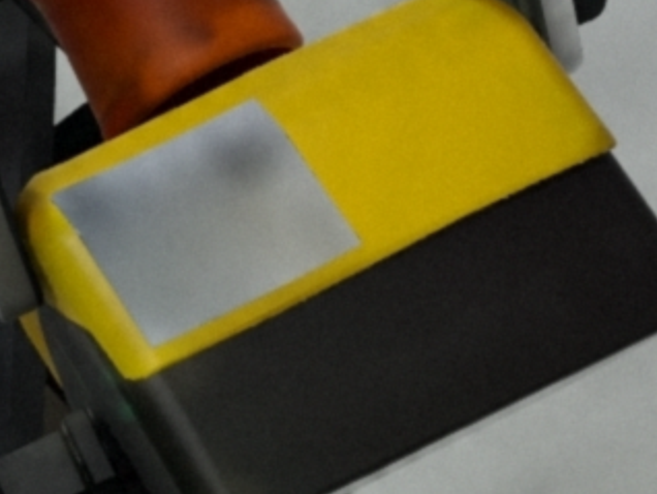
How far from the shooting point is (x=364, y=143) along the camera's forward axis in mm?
232

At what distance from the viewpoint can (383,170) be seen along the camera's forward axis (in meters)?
0.232

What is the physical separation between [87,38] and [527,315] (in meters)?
0.080

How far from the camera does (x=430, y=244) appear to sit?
23.2 cm

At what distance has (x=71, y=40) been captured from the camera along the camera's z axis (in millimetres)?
261

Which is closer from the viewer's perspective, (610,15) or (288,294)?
(288,294)

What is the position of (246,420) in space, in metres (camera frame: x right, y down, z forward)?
(-0.011, 0.022, 0.220)

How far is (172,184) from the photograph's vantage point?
227 millimetres

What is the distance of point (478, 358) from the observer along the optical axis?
0.747ft

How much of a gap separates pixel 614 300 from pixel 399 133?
0.122 ft

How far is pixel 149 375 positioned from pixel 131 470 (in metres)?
0.040

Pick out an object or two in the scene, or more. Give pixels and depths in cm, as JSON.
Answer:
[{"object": "yellow emergency stop box", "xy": [341, 340], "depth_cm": 22.5}]

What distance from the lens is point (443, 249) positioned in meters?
0.232

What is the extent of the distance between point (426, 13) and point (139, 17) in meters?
0.044

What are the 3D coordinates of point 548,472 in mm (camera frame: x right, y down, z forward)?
(55, 57, 431)

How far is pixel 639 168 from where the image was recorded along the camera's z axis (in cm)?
47.2
